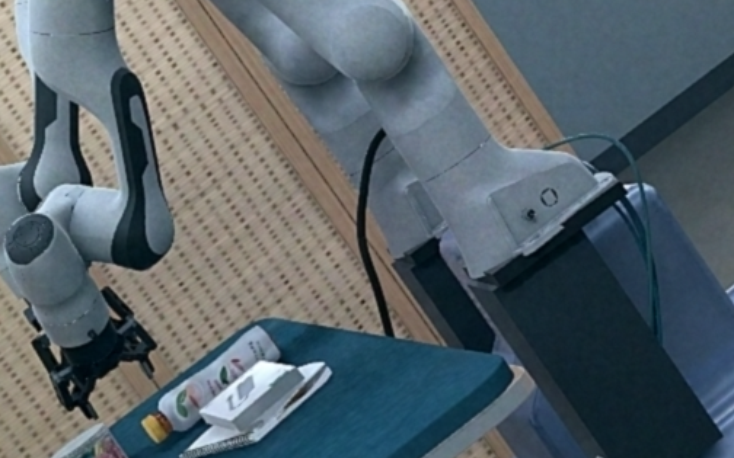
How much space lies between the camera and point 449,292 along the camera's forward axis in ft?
12.062

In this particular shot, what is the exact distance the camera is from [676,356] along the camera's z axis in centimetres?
343.2

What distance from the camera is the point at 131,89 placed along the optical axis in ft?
10.531

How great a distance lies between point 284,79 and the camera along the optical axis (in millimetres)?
3686

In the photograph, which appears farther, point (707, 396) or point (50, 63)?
point (707, 396)

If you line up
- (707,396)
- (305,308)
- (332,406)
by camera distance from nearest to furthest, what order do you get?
(332,406), (707,396), (305,308)

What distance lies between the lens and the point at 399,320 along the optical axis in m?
4.703

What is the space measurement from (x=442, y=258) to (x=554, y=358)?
51.1cm

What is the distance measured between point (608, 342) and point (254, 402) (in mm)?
460

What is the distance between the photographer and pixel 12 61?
447.3 cm

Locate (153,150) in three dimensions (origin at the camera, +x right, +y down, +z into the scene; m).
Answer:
(-0.273, -0.101, 3.246)

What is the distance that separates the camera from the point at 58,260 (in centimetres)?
320.0

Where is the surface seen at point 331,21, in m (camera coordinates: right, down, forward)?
(-0.044, -0.255, 3.102)

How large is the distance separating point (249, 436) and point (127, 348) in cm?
25.8

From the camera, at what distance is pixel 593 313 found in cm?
320.0

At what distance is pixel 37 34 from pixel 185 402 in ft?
2.113

